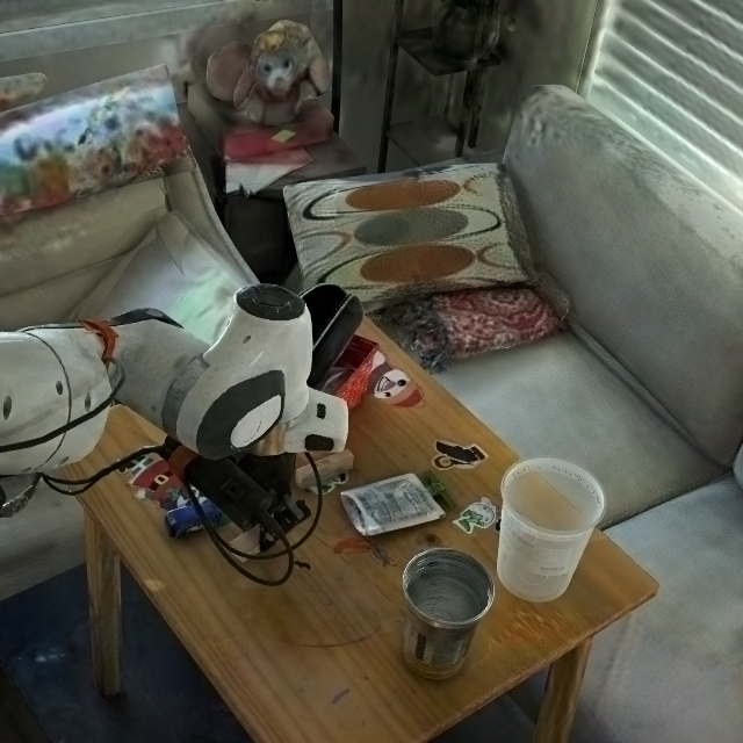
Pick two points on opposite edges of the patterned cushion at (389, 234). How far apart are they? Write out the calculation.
Actual size ~ 50.8 cm
Opposite edges: (295, 246), (522, 218)
Size in pixels = sqrt((522 - 295)**2 + (246 - 218)**2) = 229 px
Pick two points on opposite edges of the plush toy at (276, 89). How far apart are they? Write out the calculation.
Actual size ~ 21.5 cm
Opposite edges: (272, 125), (283, 31)
Size in pixels = sqrt((283 - 272)**2 + (125 - 31)**2) = 95 px
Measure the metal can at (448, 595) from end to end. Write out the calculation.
Actual size ~ 14.1 cm
Opposite edges: (448, 547), (448, 677)
Size in pixels = 677 - 547 = 130 px
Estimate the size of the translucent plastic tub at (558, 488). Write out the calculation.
Actual size ~ 16.6 cm
Opposite edges: (506, 588), (571, 461)
Size in pixels = sqrt((571 - 506)**2 + (588 - 461)**2) = 143 px
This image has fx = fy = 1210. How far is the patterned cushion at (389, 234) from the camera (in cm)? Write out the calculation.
Depth = focal length * actual size / size in pixels = 1210 * 50.8 / 229 = 268.4 cm
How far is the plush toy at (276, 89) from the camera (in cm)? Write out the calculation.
Depth = focal length * actual size / size in pixels = 1210 * 21.5 / 95 = 273.8 cm
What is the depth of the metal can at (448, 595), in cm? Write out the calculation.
Depth = focal length * actual size / size in pixels = 1210 * 14.1 / 130 = 131.2 cm
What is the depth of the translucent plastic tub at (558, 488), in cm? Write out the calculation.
Depth = focal length * actual size / size in pixels = 1210 * 16.6 / 143 = 140.5 cm
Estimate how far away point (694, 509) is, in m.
2.290
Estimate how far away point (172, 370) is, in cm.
113.5
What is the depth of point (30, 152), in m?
2.425
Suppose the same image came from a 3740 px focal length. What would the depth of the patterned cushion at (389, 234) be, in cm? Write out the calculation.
Depth = focal length * actual size / size in pixels = 3740 * 50.8 / 229 = 829.7 cm
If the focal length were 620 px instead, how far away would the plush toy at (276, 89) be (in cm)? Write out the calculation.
Depth = focal length * actual size / size in pixels = 620 * 21.5 / 95 = 140.3 cm
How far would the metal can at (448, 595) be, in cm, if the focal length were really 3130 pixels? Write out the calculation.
Depth = focal length * actual size / size in pixels = 3130 * 14.1 / 130 = 339.5 cm
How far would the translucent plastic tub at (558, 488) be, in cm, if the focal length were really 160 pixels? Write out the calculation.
Depth = focal length * actual size / size in pixels = 160 * 16.6 / 143 = 18.6 cm
